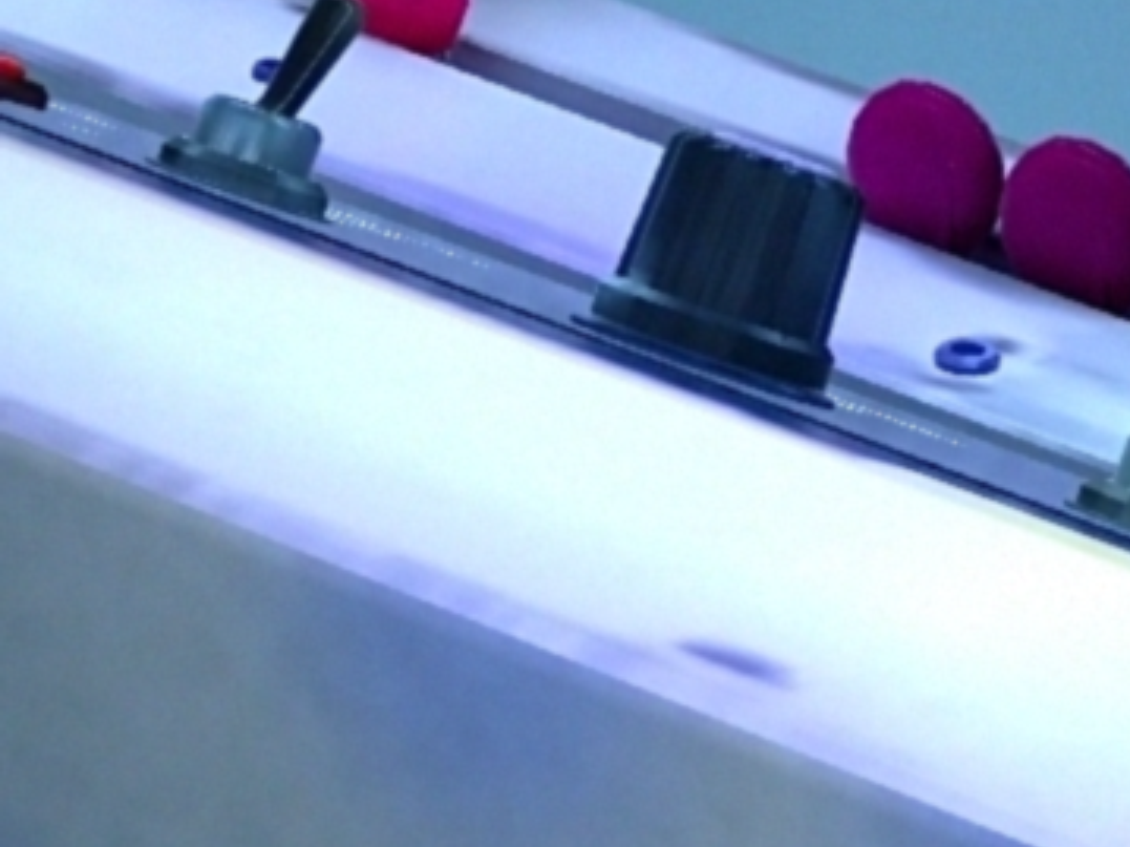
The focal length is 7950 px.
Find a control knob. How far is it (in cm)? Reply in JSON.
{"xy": [753, 231], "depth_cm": 72.4}
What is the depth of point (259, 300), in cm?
70.5
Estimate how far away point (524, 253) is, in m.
0.839
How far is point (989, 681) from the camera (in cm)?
64.4
